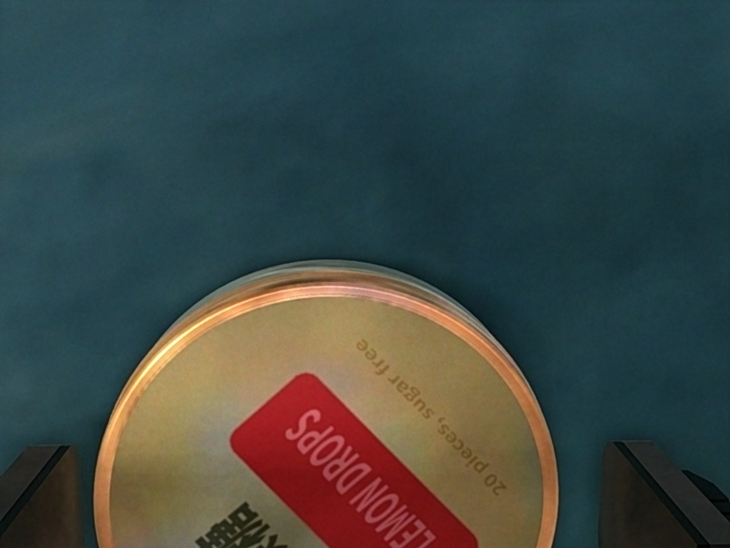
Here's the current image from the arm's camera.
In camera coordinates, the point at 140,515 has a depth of 14 cm.
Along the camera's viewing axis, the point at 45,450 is 13 cm out.
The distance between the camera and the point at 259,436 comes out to 13 cm.
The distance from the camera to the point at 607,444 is 14 cm.
